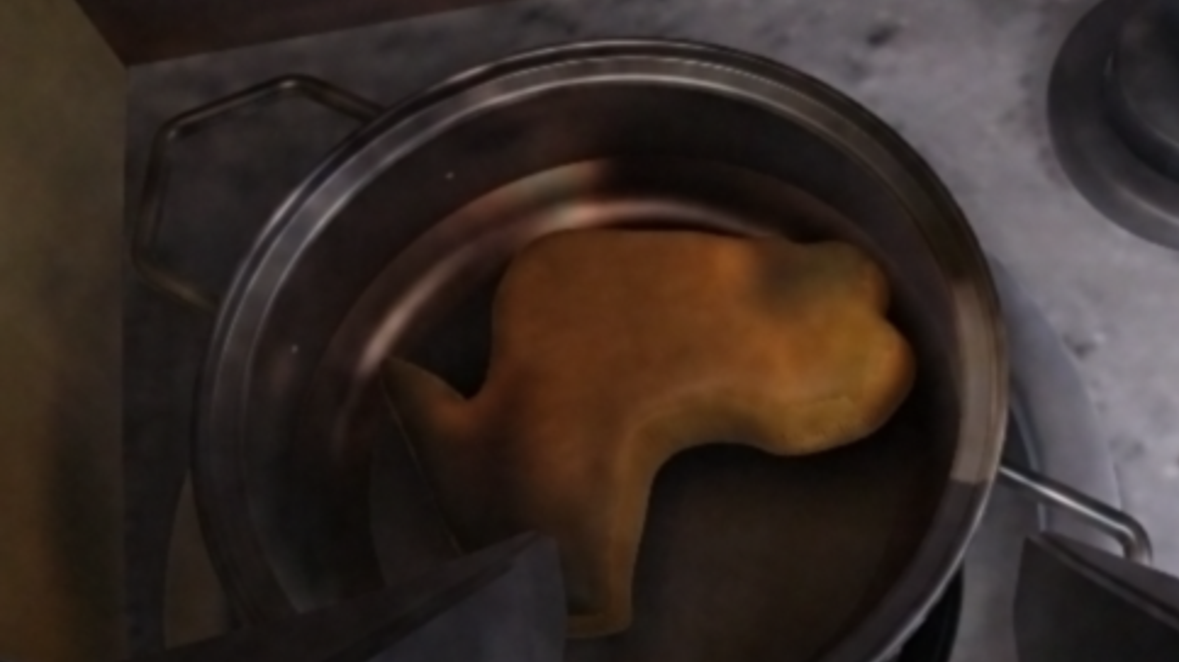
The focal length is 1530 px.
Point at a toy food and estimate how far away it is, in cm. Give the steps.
Location: (573, 424)
Endpoints: (450, 536), (822, 241)
Size in pixels = √((822 - 450)² + (536 - 241)²) = 475 px
True size ≈ 5.9 cm
Distance = focal length · true size / size in pixels = 1530 · 5.9 / 475 = 19.0 cm
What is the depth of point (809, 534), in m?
0.20
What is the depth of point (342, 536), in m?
0.20
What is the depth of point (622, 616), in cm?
18.2
